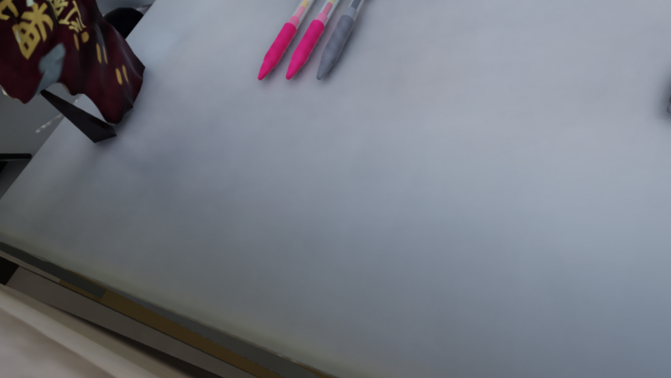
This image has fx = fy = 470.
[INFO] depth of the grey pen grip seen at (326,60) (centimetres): 34
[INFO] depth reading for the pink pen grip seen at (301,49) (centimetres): 36
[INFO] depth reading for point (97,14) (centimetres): 44
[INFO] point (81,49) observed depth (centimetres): 41
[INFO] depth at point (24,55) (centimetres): 37
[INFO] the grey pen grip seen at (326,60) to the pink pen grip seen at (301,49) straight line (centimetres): 3
